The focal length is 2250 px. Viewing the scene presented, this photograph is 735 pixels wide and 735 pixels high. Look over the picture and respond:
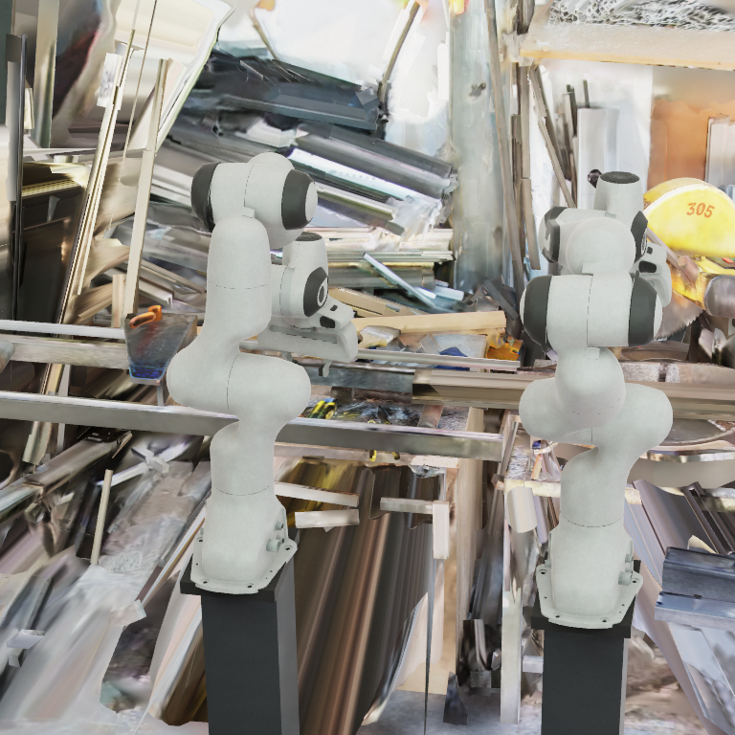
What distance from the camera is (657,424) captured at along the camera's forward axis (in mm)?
3730

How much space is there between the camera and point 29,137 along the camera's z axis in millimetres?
4888

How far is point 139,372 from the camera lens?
433.8 cm

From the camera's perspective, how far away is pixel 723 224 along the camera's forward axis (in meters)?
4.245

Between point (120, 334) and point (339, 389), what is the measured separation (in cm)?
46.0

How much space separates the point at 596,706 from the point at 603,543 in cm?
33.8

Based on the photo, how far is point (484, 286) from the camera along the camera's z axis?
15.918ft

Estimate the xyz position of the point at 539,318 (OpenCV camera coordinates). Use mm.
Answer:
(266, -76, 3480)

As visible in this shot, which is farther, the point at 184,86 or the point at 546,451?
the point at 184,86

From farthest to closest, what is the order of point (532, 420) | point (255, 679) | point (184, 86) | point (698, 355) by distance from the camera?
point (184, 86) → point (698, 355) → point (255, 679) → point (532, 420)

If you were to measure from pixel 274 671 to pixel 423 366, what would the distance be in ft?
2.617

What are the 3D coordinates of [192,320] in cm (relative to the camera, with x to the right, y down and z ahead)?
(-35.1, -9.5, 452.6)

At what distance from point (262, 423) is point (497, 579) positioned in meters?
1.081

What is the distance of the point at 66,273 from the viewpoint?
467.2cm

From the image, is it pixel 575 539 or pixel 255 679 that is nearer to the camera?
pixel 575 539

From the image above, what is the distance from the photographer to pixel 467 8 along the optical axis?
4.645 meters

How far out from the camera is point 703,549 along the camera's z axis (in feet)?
13.998

